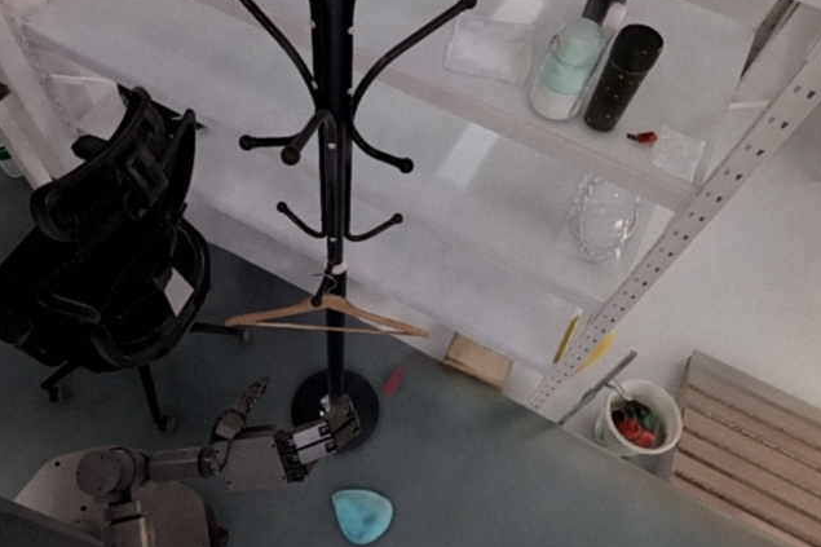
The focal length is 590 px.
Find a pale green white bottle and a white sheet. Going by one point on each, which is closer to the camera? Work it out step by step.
Pale green white bottle: pixel (574, 73), depth ≈ 109.1 cm
White sheet: pixel (494, 39), depth ≈ 129.0 cm
Comparison: 109.1 < 129.0
Closer: pale green white bottle
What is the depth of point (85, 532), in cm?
144.9
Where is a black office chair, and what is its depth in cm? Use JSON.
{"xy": [97, 241], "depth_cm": 115.8}
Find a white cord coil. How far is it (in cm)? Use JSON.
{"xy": [599, 207], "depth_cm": 161.3}
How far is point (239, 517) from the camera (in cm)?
188.3
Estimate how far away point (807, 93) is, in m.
0.883
